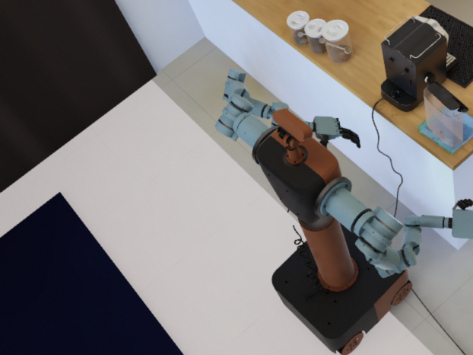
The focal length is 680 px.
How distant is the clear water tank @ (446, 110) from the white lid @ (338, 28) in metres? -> 0.6
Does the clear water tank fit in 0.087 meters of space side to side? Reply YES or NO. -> NO.
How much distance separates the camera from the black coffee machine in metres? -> 2.8
